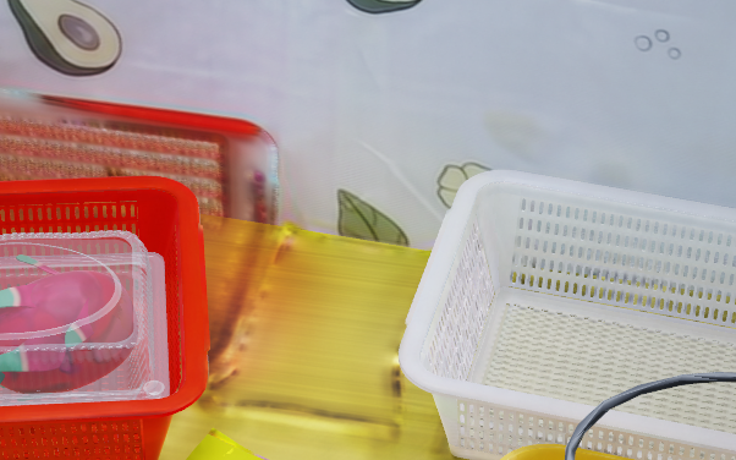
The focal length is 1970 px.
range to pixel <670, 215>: 1.50 meters
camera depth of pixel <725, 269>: 1.51 meters
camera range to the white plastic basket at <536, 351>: 1.53 meters
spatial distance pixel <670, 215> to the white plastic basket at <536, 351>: 0.15 meters
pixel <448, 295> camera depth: 1.44 meters
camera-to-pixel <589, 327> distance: 1.53 meters
